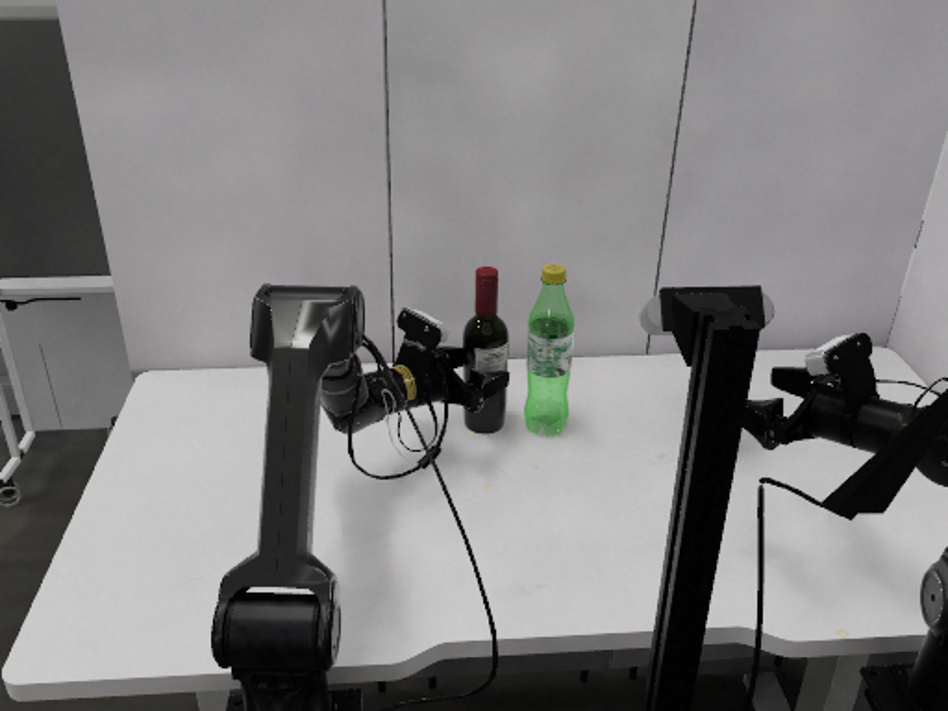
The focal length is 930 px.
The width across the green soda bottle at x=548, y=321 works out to 0.06m.
